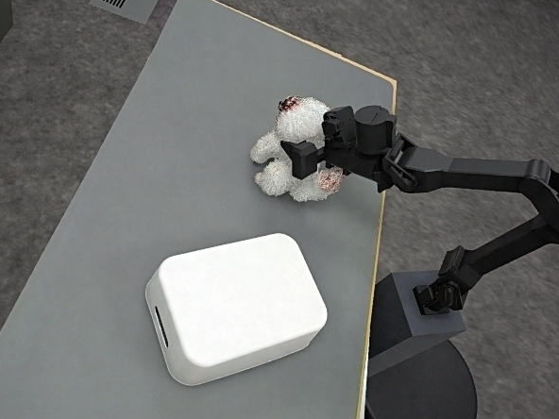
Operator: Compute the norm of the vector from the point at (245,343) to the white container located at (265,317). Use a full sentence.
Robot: The distance from the point at (245,343) to the white container located at (265,317) is 2.3 inches.
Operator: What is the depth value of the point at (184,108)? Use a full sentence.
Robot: The camera is separated from the point at (184,108) by 44.8 inches.
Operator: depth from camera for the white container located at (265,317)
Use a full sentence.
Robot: The distance from the camera to the white container located at (265,317) is 33.3 inches.
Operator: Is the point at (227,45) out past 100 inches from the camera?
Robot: No.
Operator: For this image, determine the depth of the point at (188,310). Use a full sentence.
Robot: The distance between the lens and the point at (188,310) is 31.5 inches.
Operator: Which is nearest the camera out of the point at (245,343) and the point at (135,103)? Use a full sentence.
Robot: Of the point at (245,343) and the point at (135,103), the shallower in depth is the point at (245,343).
